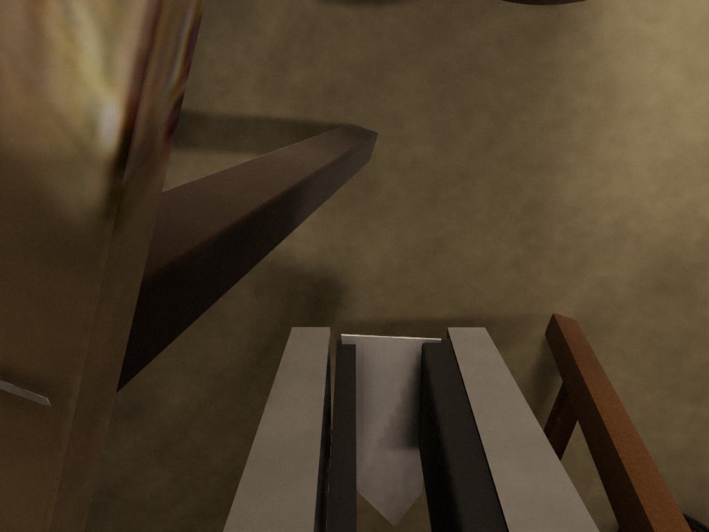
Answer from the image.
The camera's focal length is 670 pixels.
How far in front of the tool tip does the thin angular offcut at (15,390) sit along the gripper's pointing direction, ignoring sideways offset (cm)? Roughly 2.2 centimeters
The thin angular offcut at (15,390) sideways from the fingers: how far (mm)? Left by 54 millimeters
